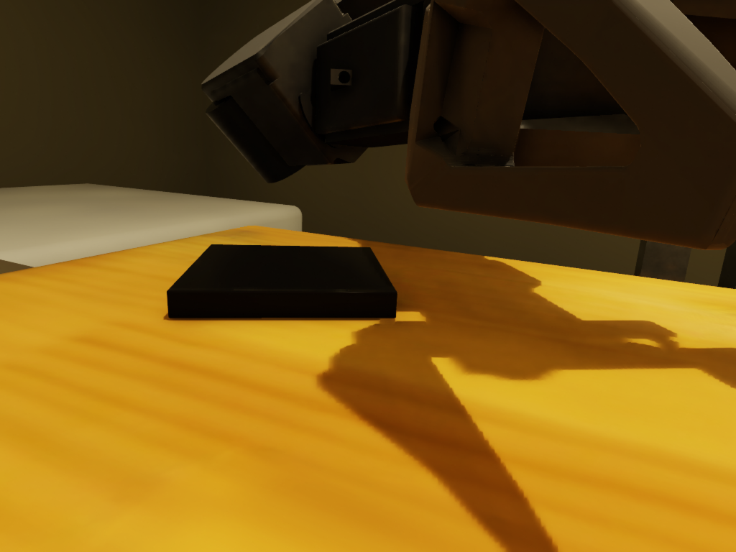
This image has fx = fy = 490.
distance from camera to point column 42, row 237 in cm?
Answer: 138.1 cm
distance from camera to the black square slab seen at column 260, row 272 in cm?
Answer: 19.3 cm
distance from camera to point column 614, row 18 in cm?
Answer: 6.7 cm
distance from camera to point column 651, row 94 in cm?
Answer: 6.3 cm
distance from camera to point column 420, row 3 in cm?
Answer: 26.8 cm
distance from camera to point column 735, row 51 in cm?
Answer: 14.1 cm
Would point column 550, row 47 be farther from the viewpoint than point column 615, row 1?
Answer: yes
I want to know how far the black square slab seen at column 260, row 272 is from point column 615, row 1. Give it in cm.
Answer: 15.1 cm
